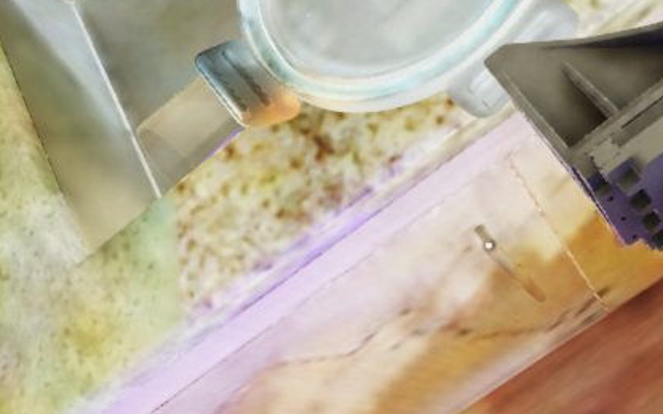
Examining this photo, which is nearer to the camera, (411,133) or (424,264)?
(411,133)

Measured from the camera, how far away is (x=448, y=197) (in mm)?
518

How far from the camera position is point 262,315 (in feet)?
1.728

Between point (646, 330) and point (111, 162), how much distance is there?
0.893m

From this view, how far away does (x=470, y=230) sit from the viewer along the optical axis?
58.0cm

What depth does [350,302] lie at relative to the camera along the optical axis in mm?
582

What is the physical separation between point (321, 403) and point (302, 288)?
0.898 feet

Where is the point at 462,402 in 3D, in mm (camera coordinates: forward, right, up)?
(1074, 190, -283)

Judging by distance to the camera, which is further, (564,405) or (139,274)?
(564,405)

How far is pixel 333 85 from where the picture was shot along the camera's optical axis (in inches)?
14.25

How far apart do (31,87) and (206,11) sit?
7.13 inches

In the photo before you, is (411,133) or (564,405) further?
(564,405)

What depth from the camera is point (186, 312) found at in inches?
17.44

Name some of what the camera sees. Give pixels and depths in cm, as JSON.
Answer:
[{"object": "cabinet door", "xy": [473, 309], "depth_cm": 74.5}]

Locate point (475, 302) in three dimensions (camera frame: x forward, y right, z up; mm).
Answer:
(731, 142, -94)

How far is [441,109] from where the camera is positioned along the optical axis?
40.9 cm

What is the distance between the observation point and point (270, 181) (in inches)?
17.47

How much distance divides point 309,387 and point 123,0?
1.380 ft
